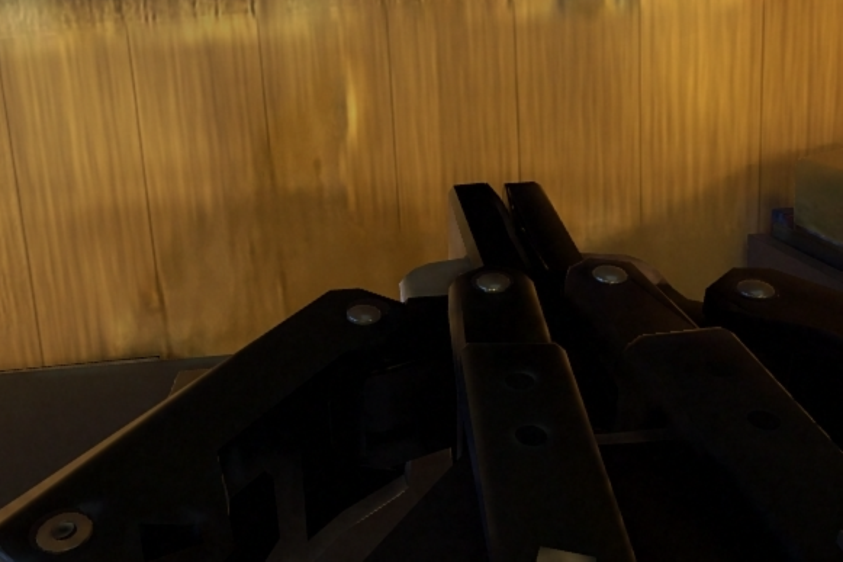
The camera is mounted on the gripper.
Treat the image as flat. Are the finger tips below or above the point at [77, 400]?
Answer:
In the image, the finger tips are above the point at [77, 400].
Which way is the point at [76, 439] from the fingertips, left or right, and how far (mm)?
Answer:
Close to 100 millimetres to the left.
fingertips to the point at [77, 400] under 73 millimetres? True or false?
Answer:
false
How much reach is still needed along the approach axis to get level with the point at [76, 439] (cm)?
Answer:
5.8 centimetres or so.
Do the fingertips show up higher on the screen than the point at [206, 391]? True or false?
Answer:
True.
